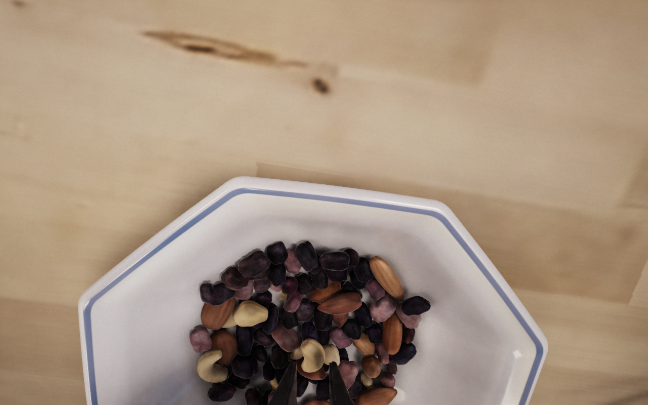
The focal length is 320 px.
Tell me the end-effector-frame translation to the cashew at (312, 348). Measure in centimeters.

0.1 left, 0.8 up, 0.9 forward

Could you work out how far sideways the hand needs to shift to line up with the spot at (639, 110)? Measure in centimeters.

14.4 right

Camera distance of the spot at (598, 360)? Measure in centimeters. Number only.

18.1

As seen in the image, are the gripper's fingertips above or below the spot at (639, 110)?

below

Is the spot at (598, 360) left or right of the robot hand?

right

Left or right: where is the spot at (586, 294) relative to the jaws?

right

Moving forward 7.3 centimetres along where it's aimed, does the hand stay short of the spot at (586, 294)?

no

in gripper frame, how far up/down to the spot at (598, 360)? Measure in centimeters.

1.5 down

